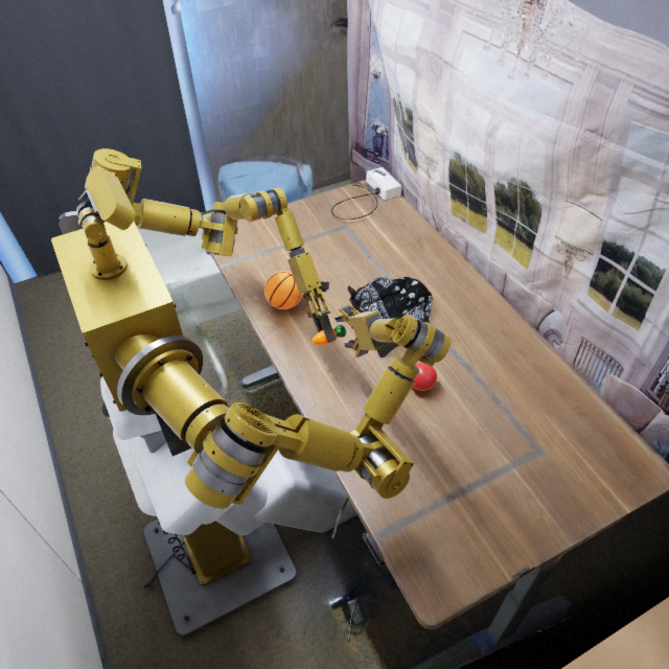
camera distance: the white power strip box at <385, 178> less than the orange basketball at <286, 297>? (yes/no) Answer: No
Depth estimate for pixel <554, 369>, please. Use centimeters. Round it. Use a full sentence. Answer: Pixel <554, 369> lies at roughly 173 centimetres from the camera.
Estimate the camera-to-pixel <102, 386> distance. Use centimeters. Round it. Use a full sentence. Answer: The camera is separated from pixel <102, 386> by 149 centimetres.
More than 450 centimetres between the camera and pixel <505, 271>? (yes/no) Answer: No
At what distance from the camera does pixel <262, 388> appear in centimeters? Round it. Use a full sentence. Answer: In camera coordinates, pixel <262, 388> has a depth of 278 centimetres.
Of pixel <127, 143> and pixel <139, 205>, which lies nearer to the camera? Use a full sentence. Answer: Comparing how far pixel <127, 143> and pixel <139, 205> are from the camera, the nearer is pixel <139, 205>.
